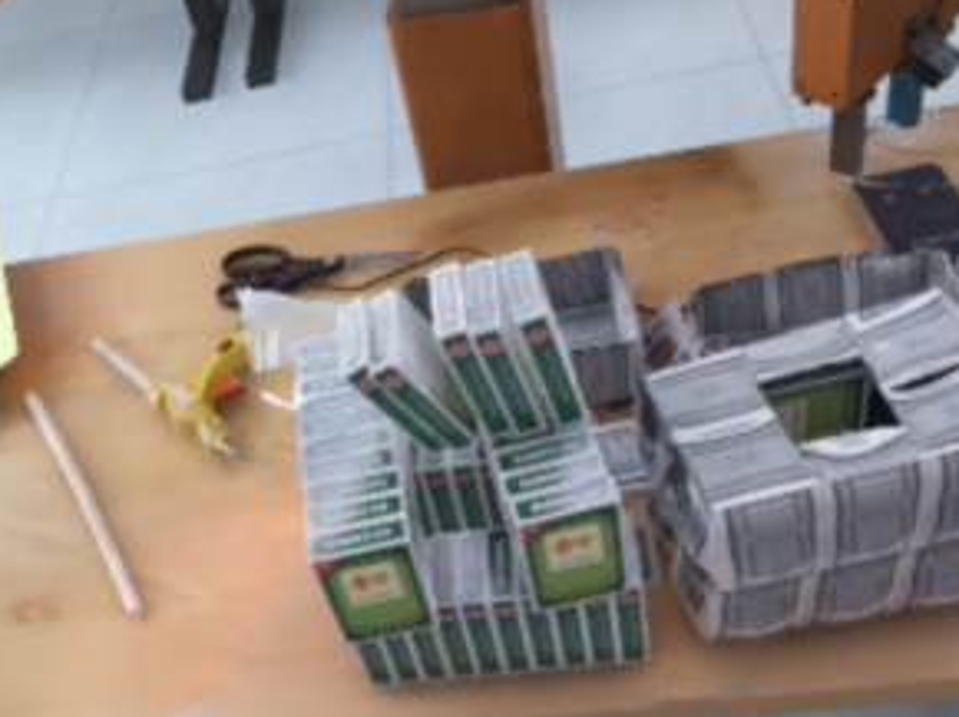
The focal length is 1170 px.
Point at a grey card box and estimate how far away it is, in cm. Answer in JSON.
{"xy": [940, 434], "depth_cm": 64.6}
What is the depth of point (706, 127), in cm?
238.5
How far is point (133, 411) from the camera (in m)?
1.07
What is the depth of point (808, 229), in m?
1.02
